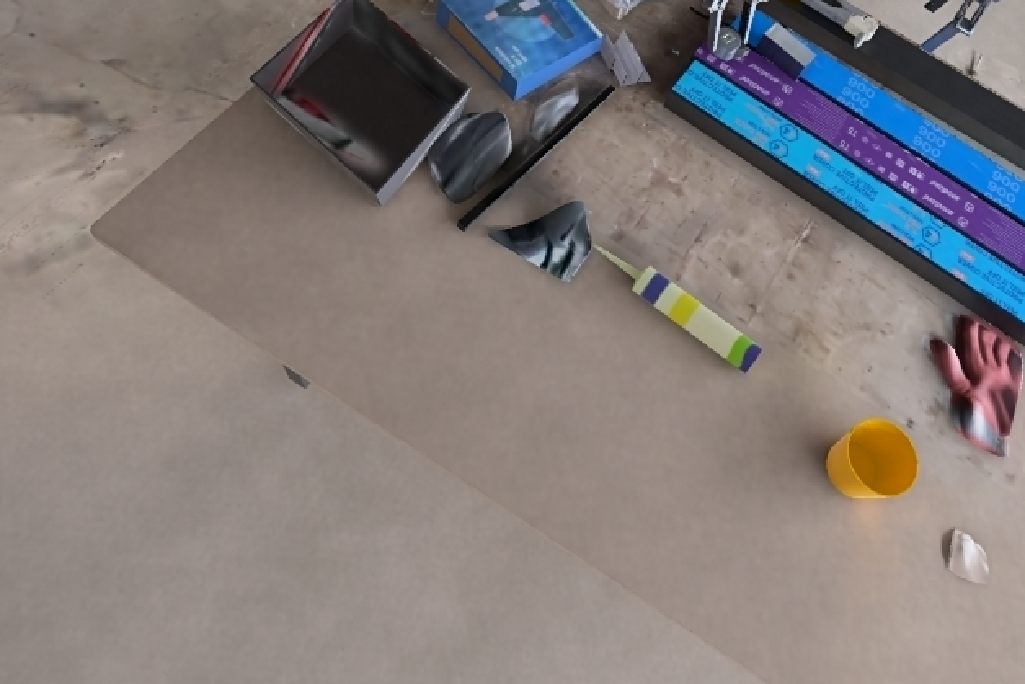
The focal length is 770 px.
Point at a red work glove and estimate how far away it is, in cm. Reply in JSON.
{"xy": [989, 418], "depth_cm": 121.8}
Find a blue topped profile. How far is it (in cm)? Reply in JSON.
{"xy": [931, 139], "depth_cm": 142.1}
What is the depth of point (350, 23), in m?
1.272
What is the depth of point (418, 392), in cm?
105.0
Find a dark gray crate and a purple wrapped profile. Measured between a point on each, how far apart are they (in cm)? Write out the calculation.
Dark gray crate: pixel (364, 54), depth: about 126.8 cm
Purple wrapped profile: pixel (887, 165), depth: about 136.8 cm
Difference in the image plane: about 91.1 cm
Depth difference = 136.8 - 126.8 = 10.0 cm
Distance = sqrt(difference in the image plane^2 + depth difference^2) = sqrt(91.1^2 + 10.0^2) = 91.6 cm
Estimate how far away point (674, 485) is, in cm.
107.3
